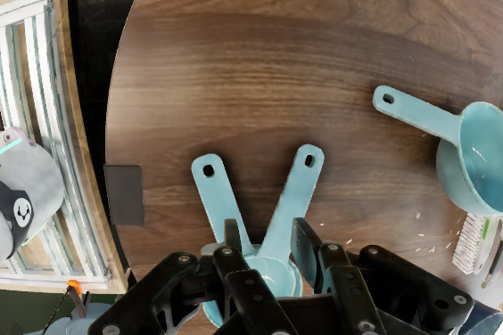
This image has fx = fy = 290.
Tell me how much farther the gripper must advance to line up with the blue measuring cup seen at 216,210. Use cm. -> 3.3 centimetres
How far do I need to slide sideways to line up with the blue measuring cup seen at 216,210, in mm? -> left: 28 millimetres
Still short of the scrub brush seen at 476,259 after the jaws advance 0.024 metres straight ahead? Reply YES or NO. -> YES
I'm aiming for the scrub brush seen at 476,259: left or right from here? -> right
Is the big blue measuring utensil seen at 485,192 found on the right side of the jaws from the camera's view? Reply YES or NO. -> YES
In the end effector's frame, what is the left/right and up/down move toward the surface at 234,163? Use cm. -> left: 1.5 centimetres and up: 3.1 centimetres
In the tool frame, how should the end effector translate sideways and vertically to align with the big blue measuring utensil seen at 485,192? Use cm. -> right: 21.6 centimetres and up: 1.4 centimetres
